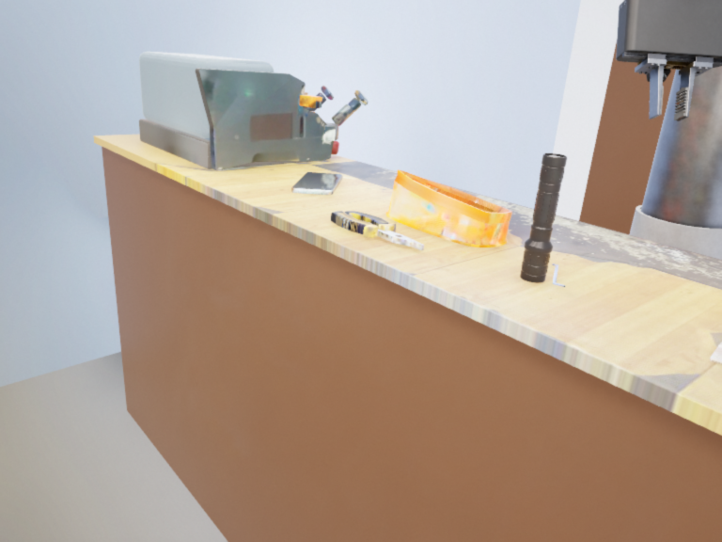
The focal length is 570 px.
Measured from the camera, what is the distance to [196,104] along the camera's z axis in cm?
115.1

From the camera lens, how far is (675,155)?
103.5 centimetres

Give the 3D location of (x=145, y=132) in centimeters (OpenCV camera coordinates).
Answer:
(-52.9, -34.0, 139.6)

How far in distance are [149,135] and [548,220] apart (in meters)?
1.057

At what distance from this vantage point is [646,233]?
43.10 inches

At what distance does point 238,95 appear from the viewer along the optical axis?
44.98 inches

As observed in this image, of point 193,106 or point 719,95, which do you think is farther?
point 193,106

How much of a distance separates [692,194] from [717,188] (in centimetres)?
4.0

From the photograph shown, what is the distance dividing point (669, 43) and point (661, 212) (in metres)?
0.406

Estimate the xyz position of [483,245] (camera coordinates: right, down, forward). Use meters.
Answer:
(0.171, -0.036, 0.795)

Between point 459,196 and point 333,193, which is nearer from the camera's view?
point 459,196

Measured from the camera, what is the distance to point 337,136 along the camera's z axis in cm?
133.9

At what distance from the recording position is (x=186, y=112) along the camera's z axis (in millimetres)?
1194

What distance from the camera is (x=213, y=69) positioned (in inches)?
43.50

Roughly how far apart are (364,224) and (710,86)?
66.0 centimetres

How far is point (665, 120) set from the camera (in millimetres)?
1064

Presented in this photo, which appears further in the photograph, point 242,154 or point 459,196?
point 242,154
